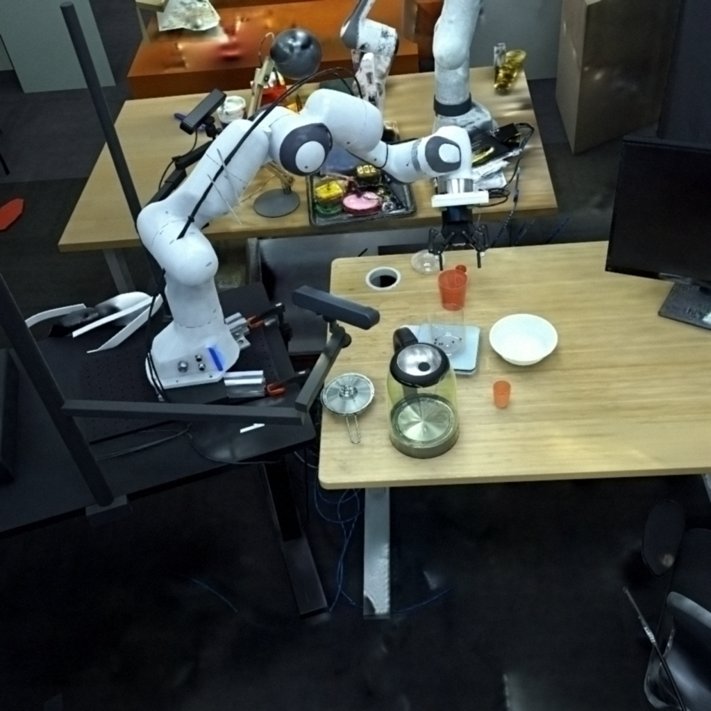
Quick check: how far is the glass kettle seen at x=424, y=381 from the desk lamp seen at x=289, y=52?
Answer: About 1.18 m
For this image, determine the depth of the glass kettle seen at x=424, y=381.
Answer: About 1.73 m
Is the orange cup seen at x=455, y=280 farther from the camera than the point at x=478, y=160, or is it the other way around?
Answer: The point at x=478, y=160
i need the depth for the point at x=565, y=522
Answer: About 2.59 m
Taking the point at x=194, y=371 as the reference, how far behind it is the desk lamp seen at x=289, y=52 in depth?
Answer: About 0.41 m
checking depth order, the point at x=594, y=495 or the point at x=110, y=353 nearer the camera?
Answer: The point at x=110, y=353
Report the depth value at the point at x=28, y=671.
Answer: About 2.42 m
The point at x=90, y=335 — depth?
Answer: About 2.25 m
